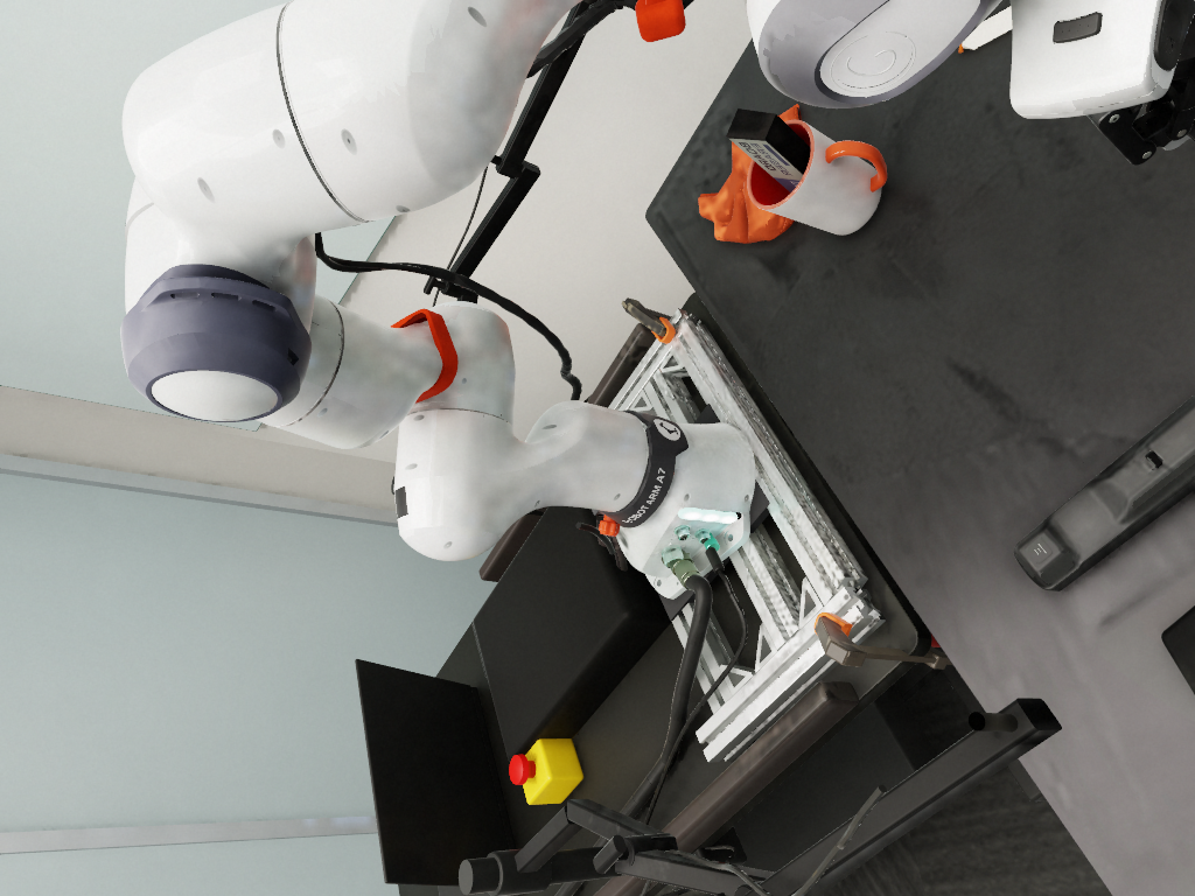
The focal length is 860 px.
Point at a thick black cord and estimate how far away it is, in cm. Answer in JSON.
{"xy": [697, 639], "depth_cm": 94.3}
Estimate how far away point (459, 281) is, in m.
0.766
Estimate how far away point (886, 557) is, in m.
0.826
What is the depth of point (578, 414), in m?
0.873
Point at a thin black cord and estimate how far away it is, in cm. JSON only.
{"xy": [719, 569], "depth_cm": 93.7}
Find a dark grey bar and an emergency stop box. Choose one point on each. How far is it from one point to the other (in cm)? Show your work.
Dark grey bar: at (1087, 519), depth ≈ 65.6 cm
Emergency stop box: at (558, 762), depth ≈ 118.0 cm
Difference across the image ≈ 56.7 cm
Depth difference = 118.0 − 65.6 = 52.4 cm
Total distance = √(difference across the image² + depth difference²) = √(56.7² + 52.4²) = 77.2 cm
